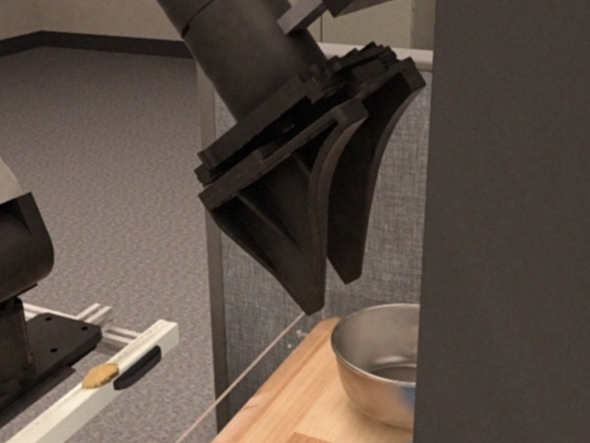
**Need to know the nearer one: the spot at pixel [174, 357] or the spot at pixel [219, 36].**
The spot at pixel [219, 36].

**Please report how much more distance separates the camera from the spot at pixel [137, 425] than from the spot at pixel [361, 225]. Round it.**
45 inches.

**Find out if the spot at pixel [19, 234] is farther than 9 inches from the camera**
Yep.

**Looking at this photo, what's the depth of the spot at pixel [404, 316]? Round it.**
27 inches.

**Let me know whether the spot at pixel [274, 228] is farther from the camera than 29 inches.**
Nope.

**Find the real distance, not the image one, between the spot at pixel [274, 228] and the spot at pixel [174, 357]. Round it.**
58 inches.

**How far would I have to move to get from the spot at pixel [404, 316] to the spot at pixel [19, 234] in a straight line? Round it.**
12 inches.

